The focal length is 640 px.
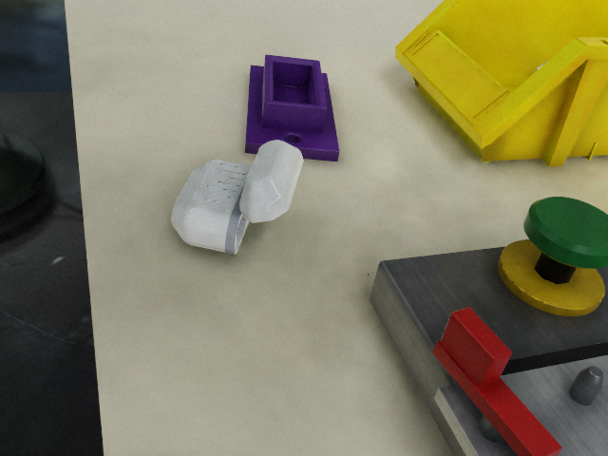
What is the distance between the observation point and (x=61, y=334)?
1171mm

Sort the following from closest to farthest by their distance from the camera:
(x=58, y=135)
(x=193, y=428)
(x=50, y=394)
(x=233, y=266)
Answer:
(x=193, y=428)
(x=233, y=266)
(x=50, y=394)
(x=58, y=135)

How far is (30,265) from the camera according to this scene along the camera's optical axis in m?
1.301

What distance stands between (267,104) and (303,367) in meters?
0.167

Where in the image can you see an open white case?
[234,189]

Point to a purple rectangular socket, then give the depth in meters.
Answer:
(299, 95), 0.406 meters

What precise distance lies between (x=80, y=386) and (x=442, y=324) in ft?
3.249

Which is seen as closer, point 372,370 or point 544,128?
point 372,370

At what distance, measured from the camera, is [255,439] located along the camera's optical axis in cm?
21.1

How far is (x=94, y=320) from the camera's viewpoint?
242mm

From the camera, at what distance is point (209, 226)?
10.61 inches

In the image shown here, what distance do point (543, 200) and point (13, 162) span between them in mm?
1503

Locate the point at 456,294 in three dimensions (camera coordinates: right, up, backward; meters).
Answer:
(0.059, -0.026, -0.245)

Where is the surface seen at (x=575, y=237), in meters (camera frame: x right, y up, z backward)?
(0.099, -0.003, -0.233)

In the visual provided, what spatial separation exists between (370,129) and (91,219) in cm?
18.1

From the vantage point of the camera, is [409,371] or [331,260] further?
[331,260]

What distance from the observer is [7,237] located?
1358 mm

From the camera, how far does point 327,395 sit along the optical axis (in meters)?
0.229

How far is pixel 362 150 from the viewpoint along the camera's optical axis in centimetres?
37.1
